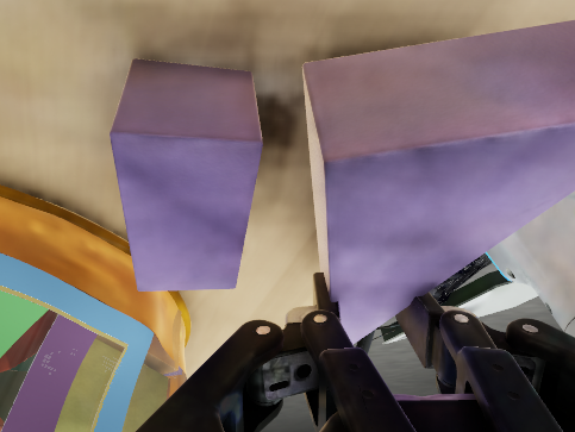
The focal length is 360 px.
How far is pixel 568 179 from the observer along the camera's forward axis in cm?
8.8

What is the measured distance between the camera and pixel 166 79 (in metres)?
0.10

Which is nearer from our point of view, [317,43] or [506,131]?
[506,131]

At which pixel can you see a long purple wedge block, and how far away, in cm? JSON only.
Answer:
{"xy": [444, 131], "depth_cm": 7.5}

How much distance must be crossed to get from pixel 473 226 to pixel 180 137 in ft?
0.27

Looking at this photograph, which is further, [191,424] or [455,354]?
[455,354]

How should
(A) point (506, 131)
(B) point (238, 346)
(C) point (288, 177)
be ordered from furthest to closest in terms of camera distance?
(C) point (288, 177), (B) point (238, 346), (A) point (506, 131)

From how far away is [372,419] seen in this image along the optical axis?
75 mm

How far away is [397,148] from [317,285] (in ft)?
0.28

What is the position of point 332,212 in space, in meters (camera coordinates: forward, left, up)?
(0.089, -0.011, 0.001)

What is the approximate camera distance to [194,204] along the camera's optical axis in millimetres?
107

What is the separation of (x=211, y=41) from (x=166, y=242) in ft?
0.21

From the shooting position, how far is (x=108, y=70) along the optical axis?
4.33 inches

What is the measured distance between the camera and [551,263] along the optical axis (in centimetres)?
22.8

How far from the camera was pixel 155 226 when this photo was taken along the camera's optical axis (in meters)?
0.11

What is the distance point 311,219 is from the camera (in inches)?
7.20

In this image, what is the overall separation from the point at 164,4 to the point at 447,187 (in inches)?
3.53

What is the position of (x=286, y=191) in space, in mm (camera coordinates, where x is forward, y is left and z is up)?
(164, 1, 12)
